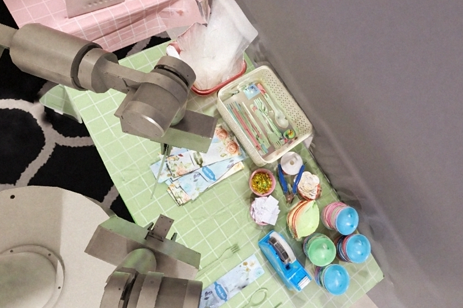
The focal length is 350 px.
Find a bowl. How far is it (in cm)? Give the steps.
Position in the image: (339, 282)
Opposite edges: (323, 280), (349, 280)
Span in the image = 349 - 323 = 26 px
Real span ≈ 7.2 cm
Distance from the camera = focal length · real span / span in the image = 350 · 7.2 / 26 = 96.9 cm
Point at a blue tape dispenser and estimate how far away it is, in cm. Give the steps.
Position in the image: (278, 251)
Opposite edges: (266, 234), (303, 288)
Span in the image = √((303 - 266)² + (288 - 234)²) = 65 px
Real span ≈ 17.2 cm
Distance from the camera = focal length · real span / span in the image = 350 · 17.2 / 65 = 92.6 cm
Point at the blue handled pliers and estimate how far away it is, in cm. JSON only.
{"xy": [285, 188], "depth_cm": 106.0}
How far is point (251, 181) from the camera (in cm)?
104.1
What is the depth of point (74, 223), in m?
0.976
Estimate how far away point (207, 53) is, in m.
0.917
